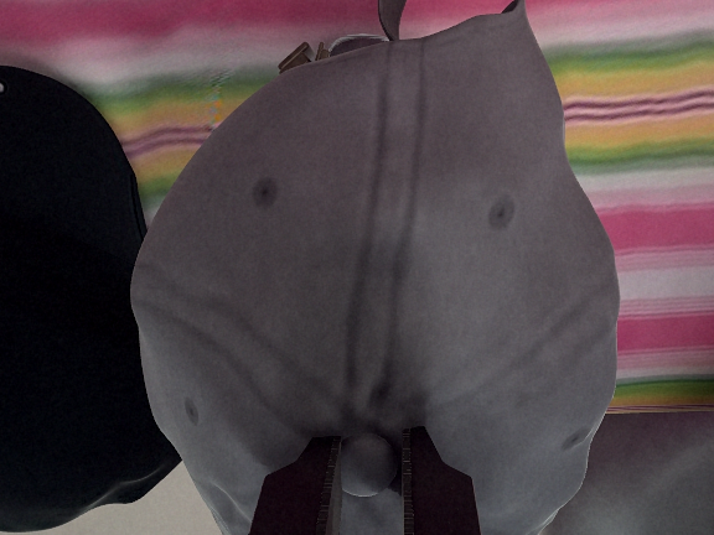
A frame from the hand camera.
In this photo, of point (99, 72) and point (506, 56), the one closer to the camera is point (506, 56).
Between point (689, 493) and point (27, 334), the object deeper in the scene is point (689, 493).
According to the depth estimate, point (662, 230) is 0.344 metres from the camera.
